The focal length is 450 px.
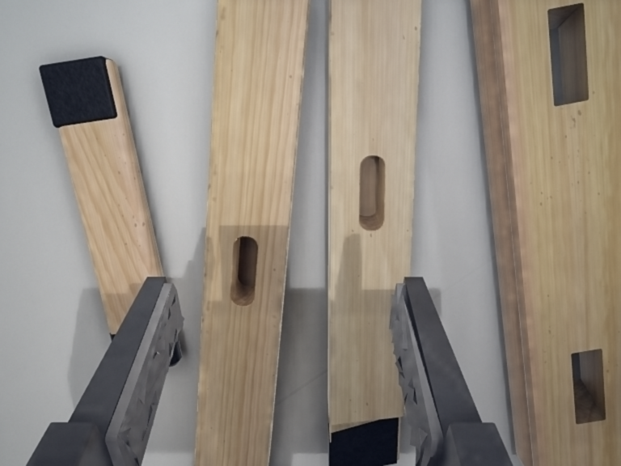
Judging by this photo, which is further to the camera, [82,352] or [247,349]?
[82,352]

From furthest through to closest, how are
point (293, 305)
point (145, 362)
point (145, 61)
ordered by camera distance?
point (293, 305)
point (145, 61)
point (145, 362)

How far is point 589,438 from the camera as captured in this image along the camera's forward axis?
19.6 cm

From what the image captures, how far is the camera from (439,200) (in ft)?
0.663

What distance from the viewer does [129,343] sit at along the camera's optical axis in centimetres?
9.0

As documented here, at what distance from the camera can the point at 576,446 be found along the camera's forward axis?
0.197 metres

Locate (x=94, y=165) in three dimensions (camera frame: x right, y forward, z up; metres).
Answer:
(-0.091, 0.188, 0.028)

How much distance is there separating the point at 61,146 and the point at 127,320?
13.7 centimetres

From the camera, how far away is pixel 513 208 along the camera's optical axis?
0.581 ft

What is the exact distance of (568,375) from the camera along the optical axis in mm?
190

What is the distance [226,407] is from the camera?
7.85 inches

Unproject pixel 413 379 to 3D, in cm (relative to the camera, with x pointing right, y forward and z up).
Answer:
(2.0, 8.6, -2.8)

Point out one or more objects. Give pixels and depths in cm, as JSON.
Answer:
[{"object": "wooden crossbar", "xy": [128, 222], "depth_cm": 19.3}, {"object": "wooden leg", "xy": [247, 235], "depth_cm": 18.3}]

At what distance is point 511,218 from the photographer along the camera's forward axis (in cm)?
18.1

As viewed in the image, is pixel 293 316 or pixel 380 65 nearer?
pixel 380 65

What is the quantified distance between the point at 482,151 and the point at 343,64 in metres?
0.075

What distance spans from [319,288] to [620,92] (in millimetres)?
143

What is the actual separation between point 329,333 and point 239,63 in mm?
116
